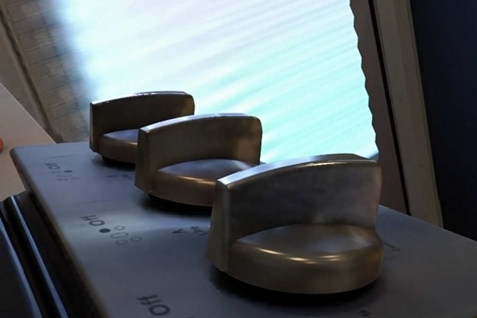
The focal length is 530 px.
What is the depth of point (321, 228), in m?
0.154
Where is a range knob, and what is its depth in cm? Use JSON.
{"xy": [294, 206], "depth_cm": 15.4}
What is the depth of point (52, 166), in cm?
25.6
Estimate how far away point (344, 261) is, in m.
0.143
